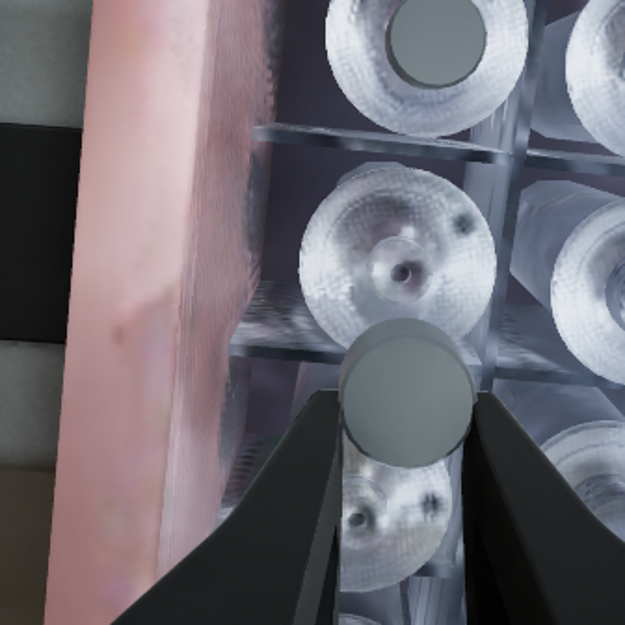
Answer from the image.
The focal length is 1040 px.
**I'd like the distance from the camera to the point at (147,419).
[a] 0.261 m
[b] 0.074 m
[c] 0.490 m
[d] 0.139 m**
d

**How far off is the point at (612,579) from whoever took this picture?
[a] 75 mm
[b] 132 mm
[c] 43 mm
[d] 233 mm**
a

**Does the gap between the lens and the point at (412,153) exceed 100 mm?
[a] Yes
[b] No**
a

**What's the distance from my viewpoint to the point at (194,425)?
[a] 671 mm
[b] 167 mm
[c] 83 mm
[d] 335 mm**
b

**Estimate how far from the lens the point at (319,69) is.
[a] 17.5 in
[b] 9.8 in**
b

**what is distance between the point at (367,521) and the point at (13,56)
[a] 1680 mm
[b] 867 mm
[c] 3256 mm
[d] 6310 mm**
b

